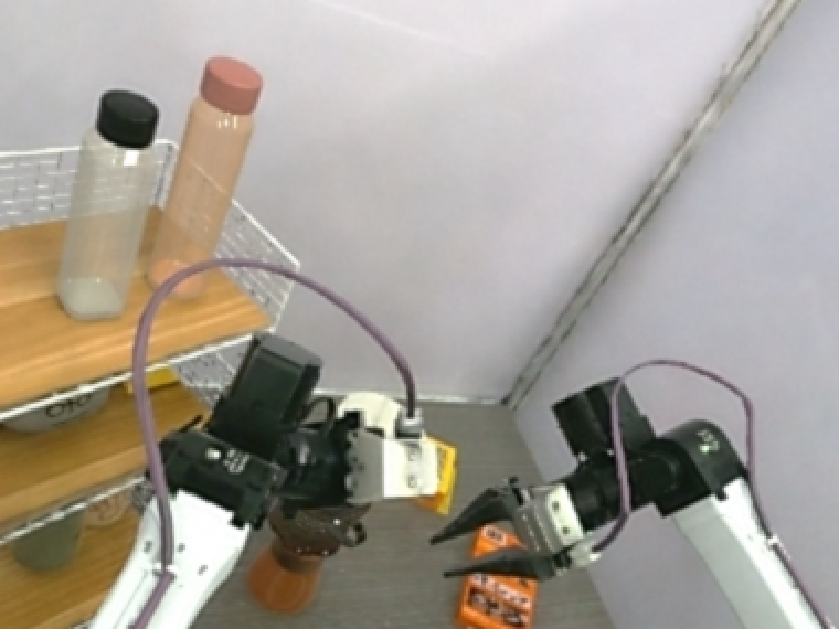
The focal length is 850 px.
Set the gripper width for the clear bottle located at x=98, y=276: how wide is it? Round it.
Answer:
5 cm
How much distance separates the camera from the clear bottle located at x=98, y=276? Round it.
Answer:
67 cm
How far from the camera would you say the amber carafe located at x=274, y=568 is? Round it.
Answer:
102 cm
